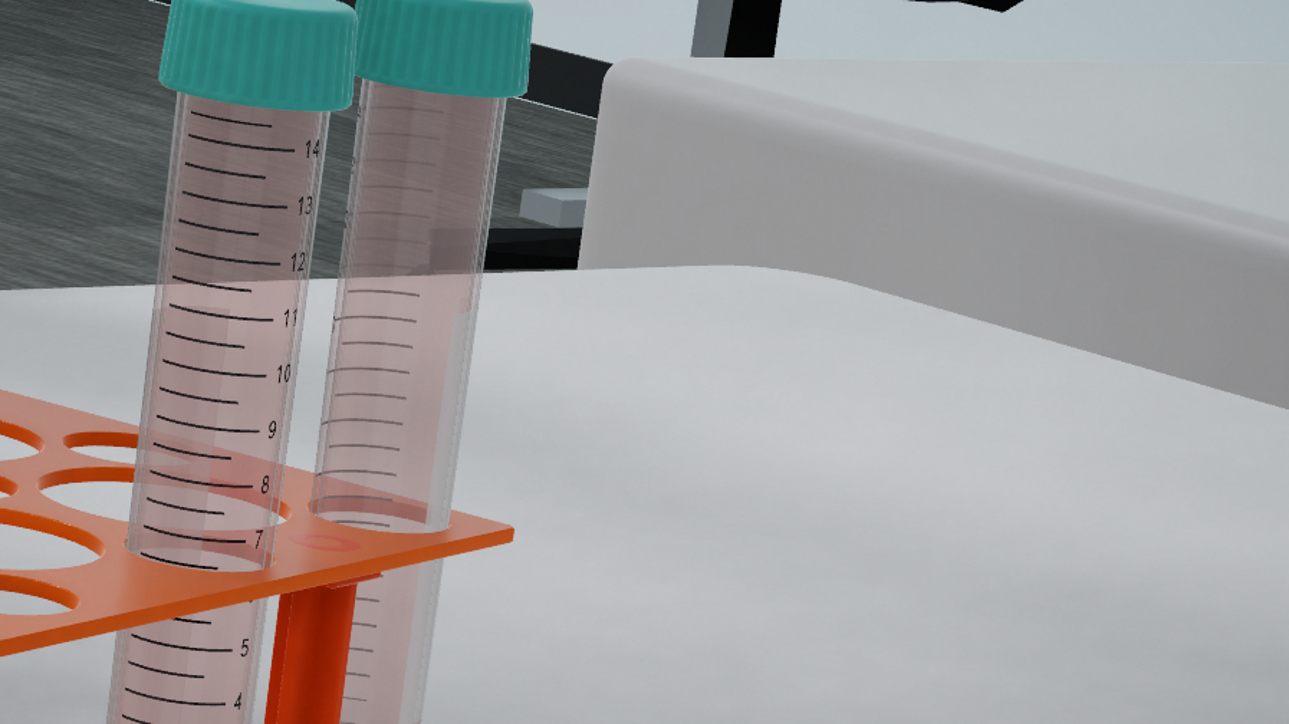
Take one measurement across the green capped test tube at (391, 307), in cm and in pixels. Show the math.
Physical span ≈ 1.7 cm
Edges: (334, 300), (476, 319)
Span in pixels = sqrt((476 - 334)^2 + (319 - 300)^2) = 143 px
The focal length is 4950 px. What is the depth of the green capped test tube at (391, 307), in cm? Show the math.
Distance = focal length * physical span / span in pixels = 4950 * 1.7 / 143 = 58.8 cm
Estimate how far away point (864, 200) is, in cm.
182.2
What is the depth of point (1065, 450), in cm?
99.5
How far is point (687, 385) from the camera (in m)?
1.007
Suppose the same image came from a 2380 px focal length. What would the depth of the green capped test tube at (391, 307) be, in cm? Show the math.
Distance = focal length * physical span / span in pixels = 2380 * 1.7 / 143 = 28.3 cm
